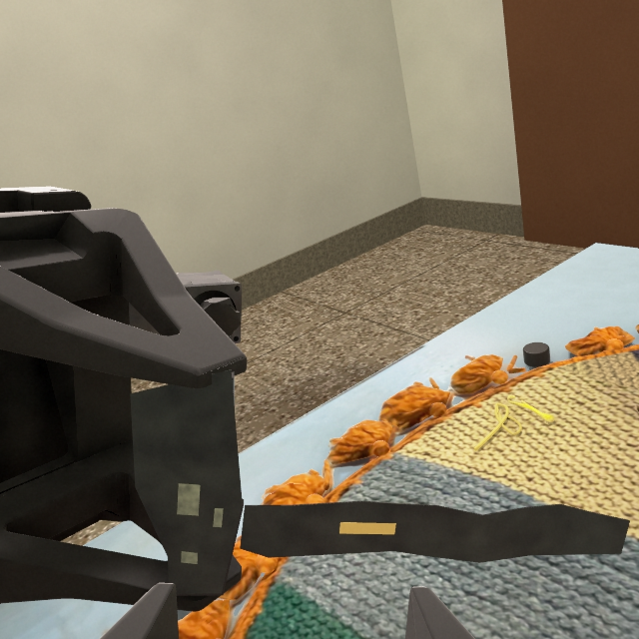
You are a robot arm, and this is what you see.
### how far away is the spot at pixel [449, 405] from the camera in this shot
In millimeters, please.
The camera is 377 mm from the spot at pixel [449, 405].

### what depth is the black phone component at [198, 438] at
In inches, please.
I'd say 4.9 in.

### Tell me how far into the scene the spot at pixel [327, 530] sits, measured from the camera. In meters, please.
Approximately 0.135 m.

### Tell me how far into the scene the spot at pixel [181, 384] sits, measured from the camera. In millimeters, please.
The camera is 121 mm from the spot at pixel [181, 384].

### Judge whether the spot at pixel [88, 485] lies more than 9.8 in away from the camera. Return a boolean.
false

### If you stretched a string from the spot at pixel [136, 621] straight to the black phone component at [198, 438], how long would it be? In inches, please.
Around 1.7 in, point to point.

